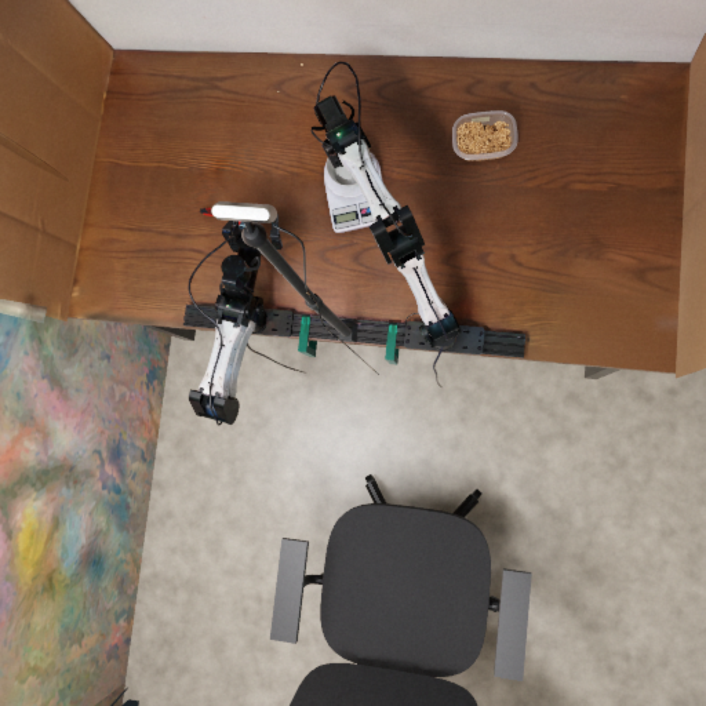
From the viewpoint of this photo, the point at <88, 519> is 2.21 m away.
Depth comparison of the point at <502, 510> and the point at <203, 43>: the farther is the point at <502, 510>.
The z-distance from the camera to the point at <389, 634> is 1.99 m.
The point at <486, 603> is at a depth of 1.96 m.
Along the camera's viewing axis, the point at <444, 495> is 2.48 m out.
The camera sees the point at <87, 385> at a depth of 2.13 m.
